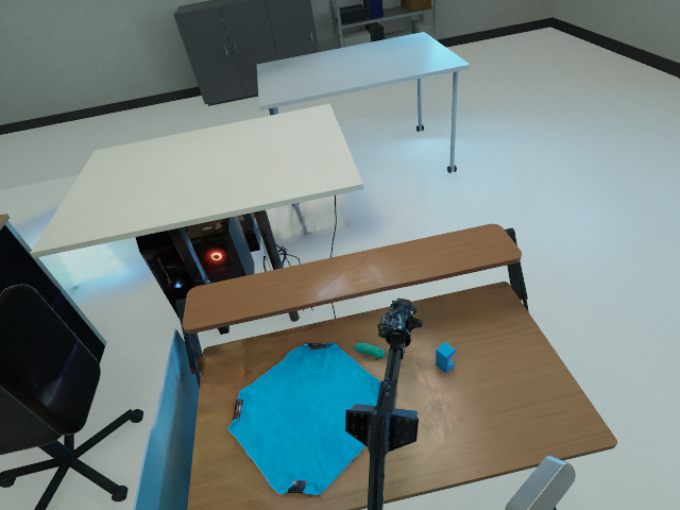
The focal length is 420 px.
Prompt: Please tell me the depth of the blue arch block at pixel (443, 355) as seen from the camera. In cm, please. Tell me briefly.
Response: About 90.0cm from the camera.

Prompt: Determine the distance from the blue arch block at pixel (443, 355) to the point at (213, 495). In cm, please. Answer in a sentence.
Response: I get 53.7cm.

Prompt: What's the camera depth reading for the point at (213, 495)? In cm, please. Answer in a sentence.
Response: That's 80.5cm.

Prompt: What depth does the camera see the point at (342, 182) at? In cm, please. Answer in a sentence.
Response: The camera is 160.5cm from the point at (342, 182).

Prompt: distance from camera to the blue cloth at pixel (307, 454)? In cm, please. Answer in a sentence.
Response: It's roughly 83.8cm from the lens.

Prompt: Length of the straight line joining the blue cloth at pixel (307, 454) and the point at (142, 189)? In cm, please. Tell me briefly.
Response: Somewhere around 139.2cm.

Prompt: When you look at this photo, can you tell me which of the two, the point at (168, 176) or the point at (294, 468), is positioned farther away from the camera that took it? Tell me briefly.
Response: The point at (168, 176).

